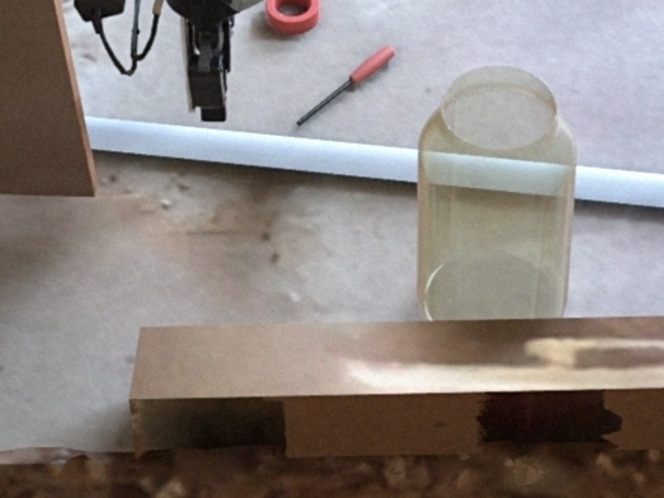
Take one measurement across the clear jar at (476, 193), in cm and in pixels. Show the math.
Real size ≈ 12.2 cm
Opposite edges: (417, 193), (574, 195)
Size in the image = √((574 − 417)² + (195 − 193)²) = 157 px
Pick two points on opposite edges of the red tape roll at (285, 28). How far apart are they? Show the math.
Real size ≈ 4.9 cm
Opposite edges: (265, 10), (319, 10)
Size in the image = 319 − 265 = 54 px
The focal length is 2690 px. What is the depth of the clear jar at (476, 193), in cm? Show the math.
Depth = focal length × real size ÷ size in the image = 2690 × 12.2 ÷ 157 = 209.0 cm
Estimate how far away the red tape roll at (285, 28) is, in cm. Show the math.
Depth = focal length × real size ÷ size in the image = 2690 × 4.9 ÷ 54 = 244.1 cm
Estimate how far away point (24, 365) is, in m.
2.18
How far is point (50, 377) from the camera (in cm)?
217.0
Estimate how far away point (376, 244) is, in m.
2.27
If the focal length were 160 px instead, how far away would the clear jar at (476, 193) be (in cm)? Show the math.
Depth = focal length × real size ÷ size in the image = 160 × 12.2 ÷ 157 = 12.4 cm
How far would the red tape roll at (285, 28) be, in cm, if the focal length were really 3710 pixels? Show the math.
Depth = focal length × real size ÷ size in the image = 3710 × 4.9 ÷ 54 = 336.6 cm
